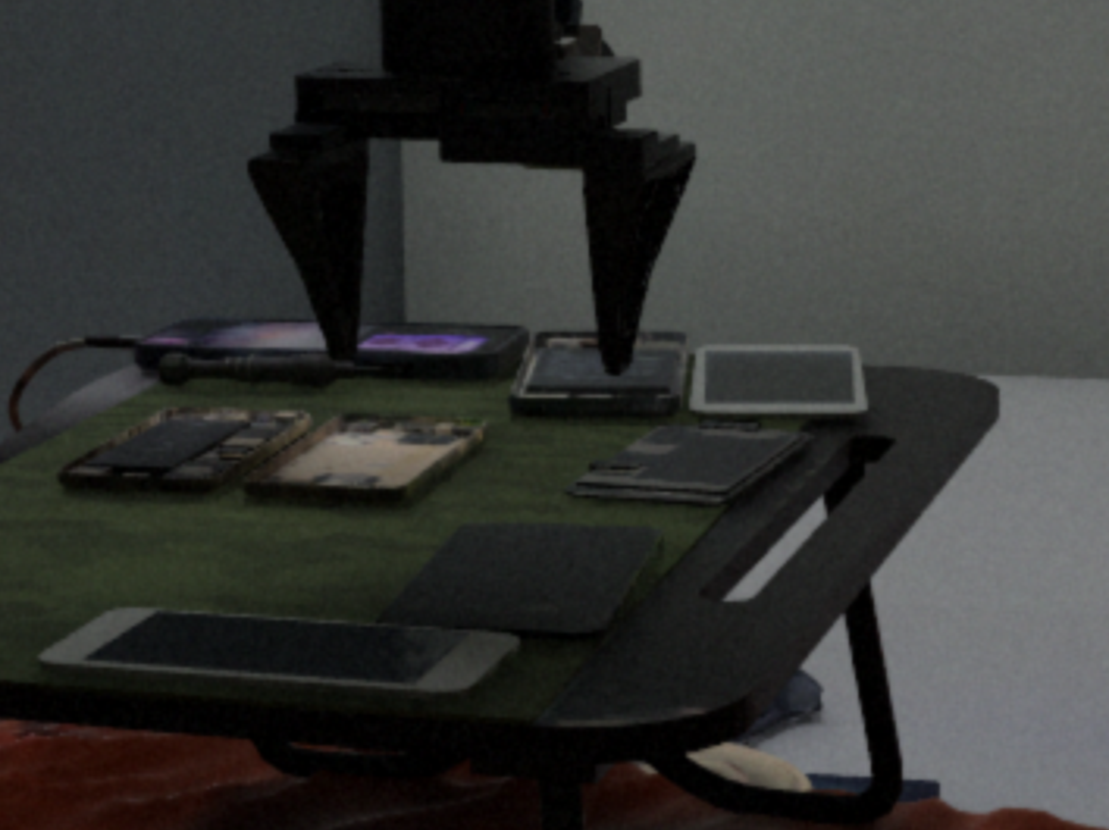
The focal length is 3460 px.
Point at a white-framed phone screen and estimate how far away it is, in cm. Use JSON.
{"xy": [314, 665], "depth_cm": 105.0}
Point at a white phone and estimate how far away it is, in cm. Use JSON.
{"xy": [809, 380], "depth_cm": 149.6}
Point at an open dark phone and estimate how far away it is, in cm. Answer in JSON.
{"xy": [556, 389], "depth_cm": 146.7}
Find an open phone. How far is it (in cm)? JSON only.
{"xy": [192, 449], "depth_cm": 137.5}
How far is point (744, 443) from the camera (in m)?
1.366
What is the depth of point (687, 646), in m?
1.086
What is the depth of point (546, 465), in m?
1.357
